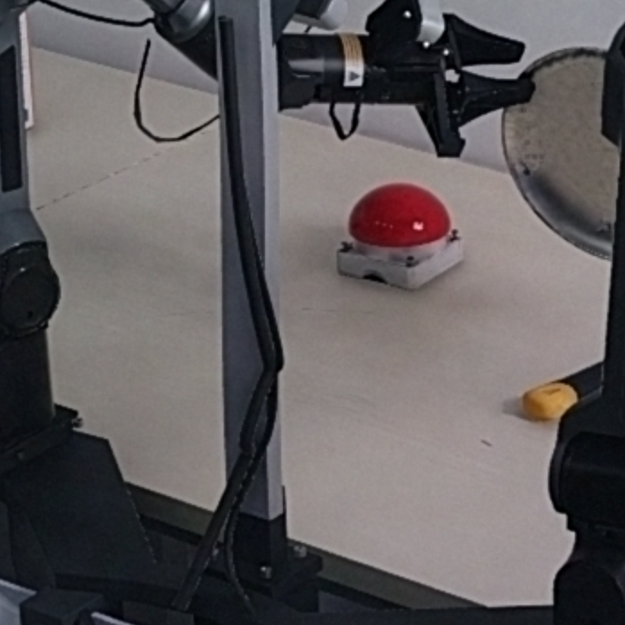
How far is the red button located at <405, 217> away from point <61, 556>?
a) 0.33 m
b) 0.61 m
Answer: b) 0.61 m
the red button located at <405, 217> further from lens than point <233, 556>
a) No
b) Yes
Answer: b) Yes
Point <27, 539> closer than point <590, 425>?
a) Yes
b) No
Answer: b) No
Please compare point <61, 556> and point <217, 294> and say which is nearer to the camera.
a) point <61, 556>
b) point <217, 294>
Answer: a) point <61, 556>
Tell me the distance from the viewpoint to point <532, 436>.
a) 3.17 m
b) 1.77 m
c) 5.66 m
Answer: a) 3.17 m
How far into the scene is point <507, 210>, counting from the camera?
a) 3.61 m
b) 5.07 m
Answer: a) 3.61 m
